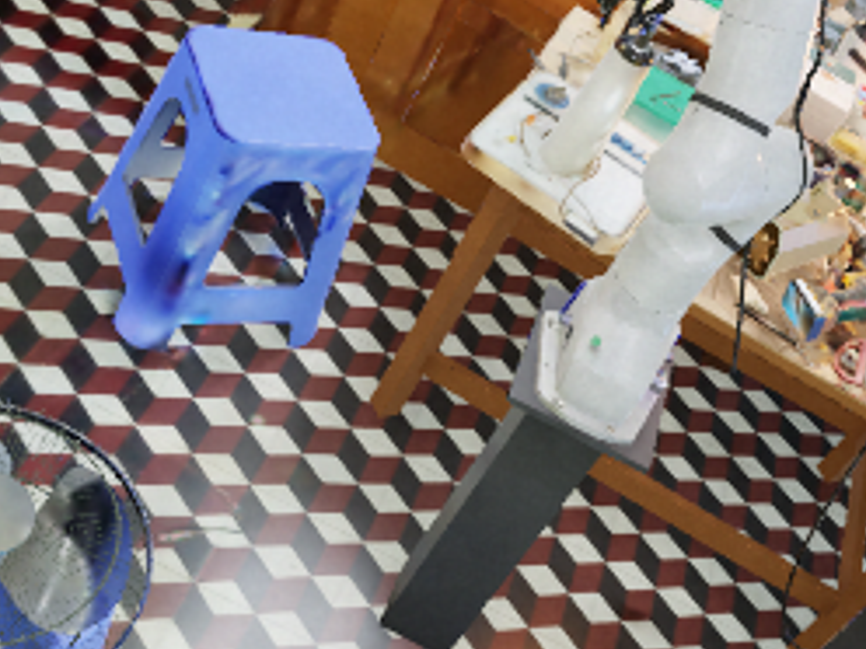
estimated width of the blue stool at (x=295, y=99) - 0.4 m
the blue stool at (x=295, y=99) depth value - 2.2 m
